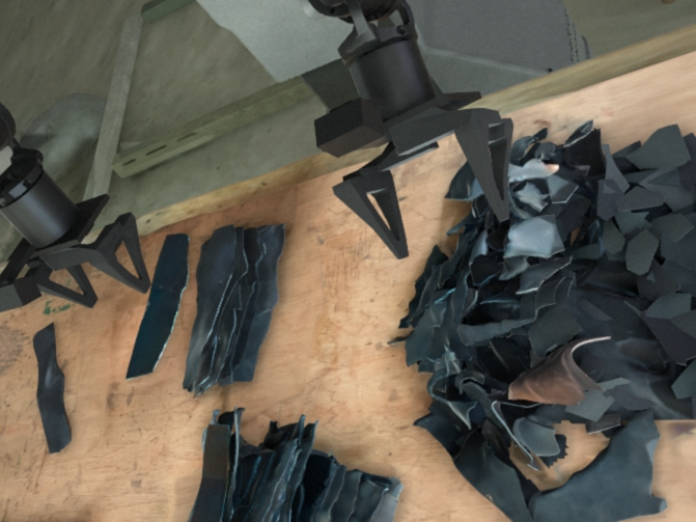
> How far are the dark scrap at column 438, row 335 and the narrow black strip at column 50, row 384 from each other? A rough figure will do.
56 cm
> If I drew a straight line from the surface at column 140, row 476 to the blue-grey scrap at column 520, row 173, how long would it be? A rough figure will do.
51 cm
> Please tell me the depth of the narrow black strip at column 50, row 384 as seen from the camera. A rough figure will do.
116 cm
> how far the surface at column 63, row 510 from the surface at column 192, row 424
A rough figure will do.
18 cm
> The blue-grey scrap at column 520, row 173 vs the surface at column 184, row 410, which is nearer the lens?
The blue-grey scrap at column 520, row 173
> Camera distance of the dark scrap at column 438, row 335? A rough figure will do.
86 cm
